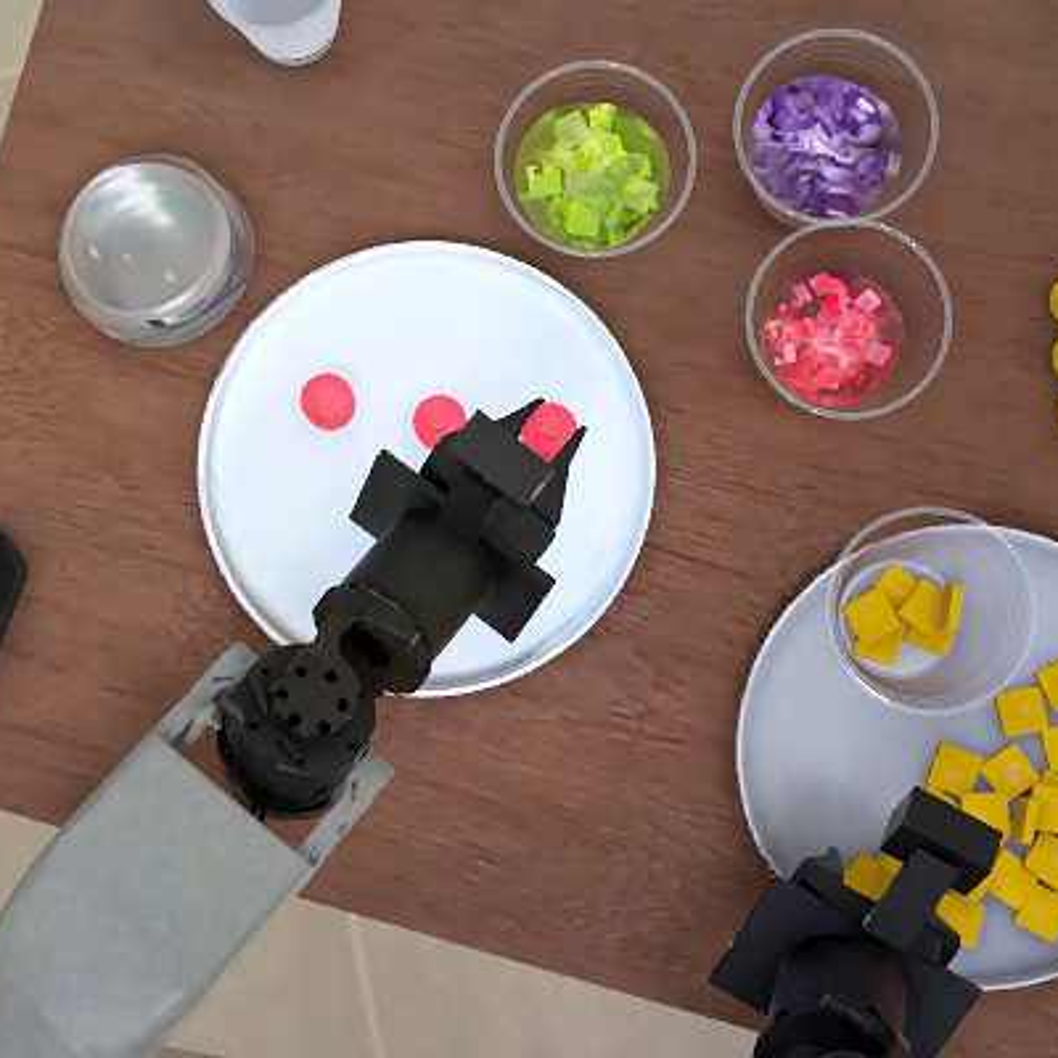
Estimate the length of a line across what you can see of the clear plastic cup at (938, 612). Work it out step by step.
True size ≈ 9.8 cm
Edges: (825, 612), (1036, 612)
Apparent size = 1036 - 825 = 211 px
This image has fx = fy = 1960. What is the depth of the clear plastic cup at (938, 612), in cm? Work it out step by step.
Depth = focal length · true size / apparent size = 1960 · 9.8 / 211 = 91.0 cm
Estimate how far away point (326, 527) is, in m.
1.033
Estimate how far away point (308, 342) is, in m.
1.043
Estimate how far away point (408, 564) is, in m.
0.899
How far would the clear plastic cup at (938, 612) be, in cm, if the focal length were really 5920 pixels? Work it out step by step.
Depth = focal length · true size / apparent size = 5920 · 9.8 / 211 = 275.0 cm
